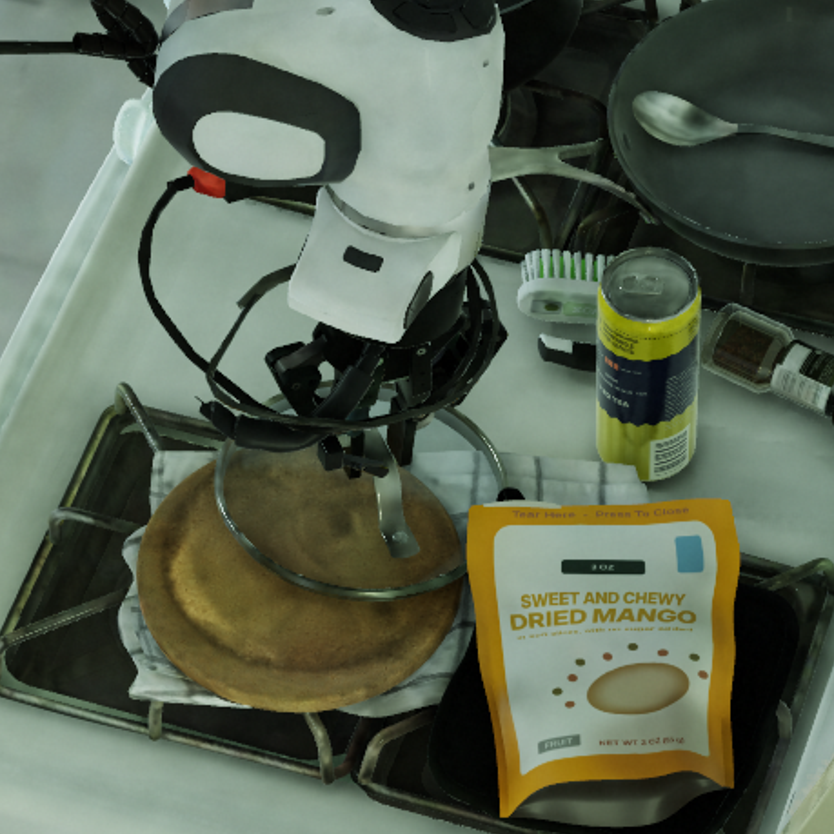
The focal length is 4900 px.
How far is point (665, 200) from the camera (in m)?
2.87
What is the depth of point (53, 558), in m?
2.81
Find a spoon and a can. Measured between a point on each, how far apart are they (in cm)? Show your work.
Spoon: pixel (673, 115), depth ≈ 291.6 cm
Can: pixel (640, 373), depth ≈ 272.1 cm
Difference in the image plane ≈ 15.7 cm
Depth difference = 291.6 - 272.1 = 19.5 cm
Distance = √(difference in the image plane² + depth difference²) = √(15.7² + 19.5²) = 25.0 cm
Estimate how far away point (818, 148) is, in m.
2.89
